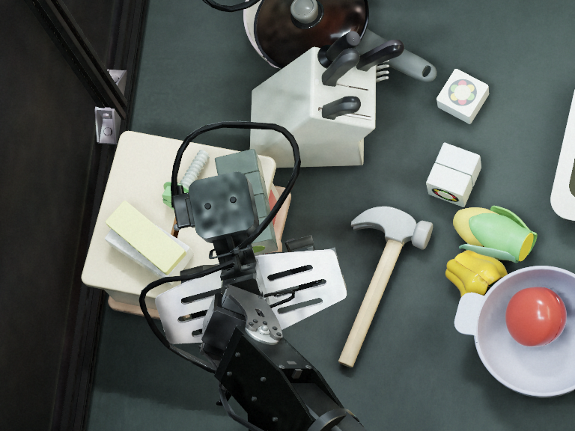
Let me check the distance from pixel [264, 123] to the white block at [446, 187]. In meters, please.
roughly 0.32 meters
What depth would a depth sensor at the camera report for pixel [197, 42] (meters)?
roughly 1.73 meters
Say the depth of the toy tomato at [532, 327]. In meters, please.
roughly 1.55 meters
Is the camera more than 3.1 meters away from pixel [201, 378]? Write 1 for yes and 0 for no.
0
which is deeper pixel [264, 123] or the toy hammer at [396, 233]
the toy hammer at [396, 233]
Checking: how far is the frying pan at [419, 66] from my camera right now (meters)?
roughly 1.65 meters
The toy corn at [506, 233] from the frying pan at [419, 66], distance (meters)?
roughly 0.19 meters
